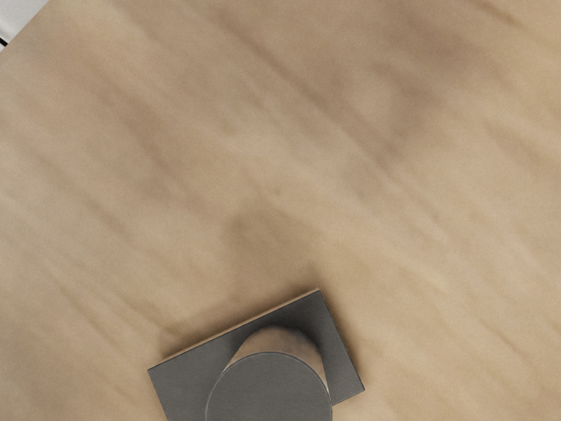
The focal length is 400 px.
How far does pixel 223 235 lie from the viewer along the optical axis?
186 millimetres

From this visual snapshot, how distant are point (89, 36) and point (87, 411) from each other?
173 mm

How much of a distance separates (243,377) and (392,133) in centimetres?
13.0

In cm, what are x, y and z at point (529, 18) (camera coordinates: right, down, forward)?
(12.2, -9.3, 19.2)

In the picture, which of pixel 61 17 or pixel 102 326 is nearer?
pixel 102 326

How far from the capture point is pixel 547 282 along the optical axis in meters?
0.175

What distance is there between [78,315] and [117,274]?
0.025 metres

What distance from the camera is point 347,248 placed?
7.17 inches

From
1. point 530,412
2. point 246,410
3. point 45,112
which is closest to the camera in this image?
point 246,410

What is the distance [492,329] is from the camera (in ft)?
0.571

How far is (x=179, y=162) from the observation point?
19.1cm

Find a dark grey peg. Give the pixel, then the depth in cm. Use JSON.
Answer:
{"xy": [281, 397], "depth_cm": 11.1}

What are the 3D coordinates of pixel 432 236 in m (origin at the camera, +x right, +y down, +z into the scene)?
(0.071, 0.012, 0.181)

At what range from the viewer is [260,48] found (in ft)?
0.646

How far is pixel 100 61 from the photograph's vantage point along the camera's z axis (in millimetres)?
200

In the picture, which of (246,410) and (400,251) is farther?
(400,251)

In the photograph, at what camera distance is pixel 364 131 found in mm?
189

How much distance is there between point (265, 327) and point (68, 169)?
117mm
